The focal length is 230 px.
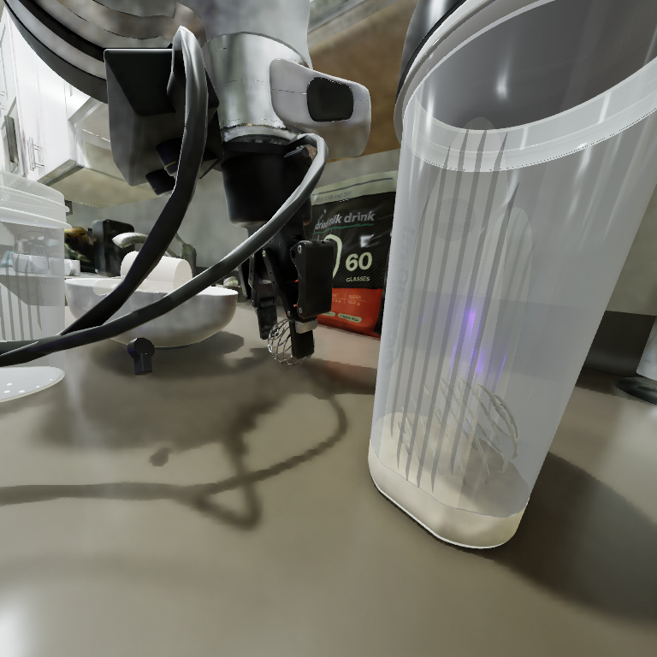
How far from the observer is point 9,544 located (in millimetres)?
76

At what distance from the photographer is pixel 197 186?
1022mm

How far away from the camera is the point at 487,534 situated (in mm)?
88

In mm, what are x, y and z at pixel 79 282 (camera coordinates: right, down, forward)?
(-269, -49, 252)

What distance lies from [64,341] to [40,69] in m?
1.851

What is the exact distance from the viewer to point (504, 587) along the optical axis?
0.262 ft

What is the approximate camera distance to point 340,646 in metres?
0.063

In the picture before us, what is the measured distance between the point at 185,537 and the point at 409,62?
188 millimetres

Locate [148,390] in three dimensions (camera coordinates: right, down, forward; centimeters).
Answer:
(-13.7, 4.7, 17.7)

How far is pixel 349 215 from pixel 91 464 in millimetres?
496

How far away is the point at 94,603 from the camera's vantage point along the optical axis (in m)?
0.065

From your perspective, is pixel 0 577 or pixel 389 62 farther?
pixel 389 62

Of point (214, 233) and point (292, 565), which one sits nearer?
point (292, 565)

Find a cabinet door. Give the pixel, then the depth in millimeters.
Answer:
(56, 123), 963 millimeters

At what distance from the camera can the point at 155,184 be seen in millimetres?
178

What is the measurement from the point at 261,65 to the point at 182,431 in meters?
0.232

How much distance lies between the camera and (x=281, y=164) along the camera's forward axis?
0.572 feet
